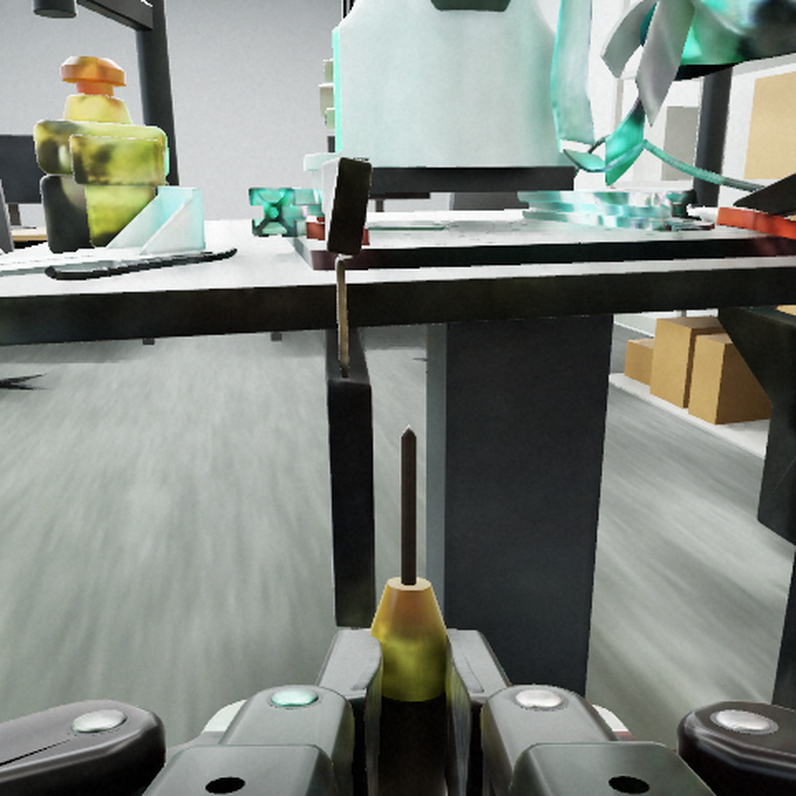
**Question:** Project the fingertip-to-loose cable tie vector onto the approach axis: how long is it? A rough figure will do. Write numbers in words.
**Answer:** Seven inches.

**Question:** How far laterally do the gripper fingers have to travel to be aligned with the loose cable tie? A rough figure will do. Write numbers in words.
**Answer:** Left five inches.

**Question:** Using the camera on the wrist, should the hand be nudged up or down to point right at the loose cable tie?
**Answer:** Up.

